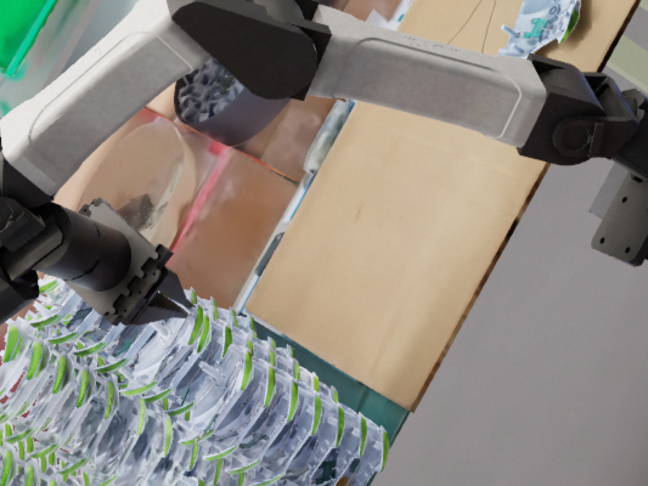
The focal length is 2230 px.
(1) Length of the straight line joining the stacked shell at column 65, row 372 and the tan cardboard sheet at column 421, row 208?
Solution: 39 cm
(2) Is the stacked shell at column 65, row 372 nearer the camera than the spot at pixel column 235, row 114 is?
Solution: yes
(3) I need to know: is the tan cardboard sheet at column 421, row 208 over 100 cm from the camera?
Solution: yes
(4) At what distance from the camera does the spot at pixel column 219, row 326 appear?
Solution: 210 cm
